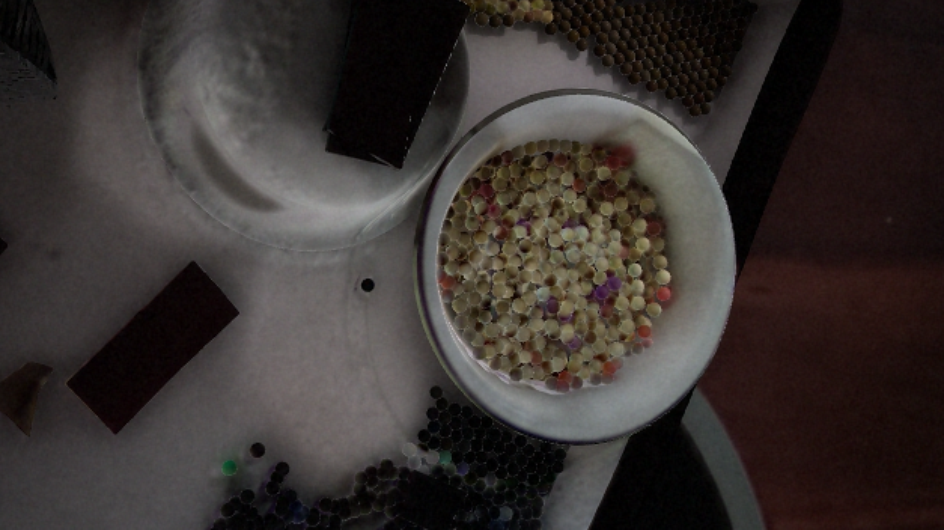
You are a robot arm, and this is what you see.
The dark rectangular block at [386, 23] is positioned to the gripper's right.
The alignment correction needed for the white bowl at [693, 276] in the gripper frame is 4.8 in to the right and 0.6 in up.
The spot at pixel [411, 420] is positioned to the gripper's right.
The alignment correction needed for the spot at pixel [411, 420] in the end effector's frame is 1.1 in to the right and 1.3 in down.
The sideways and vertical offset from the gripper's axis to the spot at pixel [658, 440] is 4.3 in to the right and 1.5 in down.
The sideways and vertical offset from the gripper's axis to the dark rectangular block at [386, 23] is 1.2 in to the right and 3.4 in up.
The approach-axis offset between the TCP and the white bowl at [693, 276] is 7.5 in.
